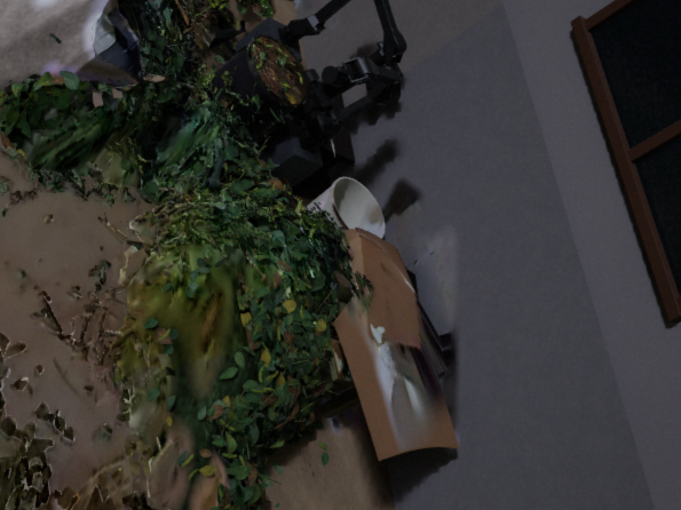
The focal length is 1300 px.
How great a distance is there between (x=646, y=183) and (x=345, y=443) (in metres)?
1.26

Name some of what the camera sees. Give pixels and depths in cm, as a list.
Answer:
- brown board (417,419): 395.8 cm
- green foliage (153,40): 392.4 cm

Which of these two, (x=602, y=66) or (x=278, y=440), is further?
(x=602, y=66)

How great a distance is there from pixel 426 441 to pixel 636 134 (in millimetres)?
1123

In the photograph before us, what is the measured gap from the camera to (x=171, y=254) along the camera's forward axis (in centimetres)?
383.2

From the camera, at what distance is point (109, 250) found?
3824 millimetres

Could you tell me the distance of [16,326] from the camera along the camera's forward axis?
3.44 meters

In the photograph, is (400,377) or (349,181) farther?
(349,181)

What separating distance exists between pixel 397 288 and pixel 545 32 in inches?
38.45

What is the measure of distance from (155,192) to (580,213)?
1.32 meters

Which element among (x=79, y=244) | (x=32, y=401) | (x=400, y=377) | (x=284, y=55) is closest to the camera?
(x=32, y=401)

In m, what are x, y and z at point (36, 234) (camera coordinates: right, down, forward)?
(-0.853, -0.056, 3.641)

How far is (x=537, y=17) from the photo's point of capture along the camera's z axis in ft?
14.16

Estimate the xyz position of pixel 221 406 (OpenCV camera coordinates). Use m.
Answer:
(-0.330, 0.421, 3.611)

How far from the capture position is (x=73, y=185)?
3.84 metres

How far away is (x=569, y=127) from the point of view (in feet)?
13.49

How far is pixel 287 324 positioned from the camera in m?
3.73

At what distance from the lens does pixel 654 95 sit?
390.7cm
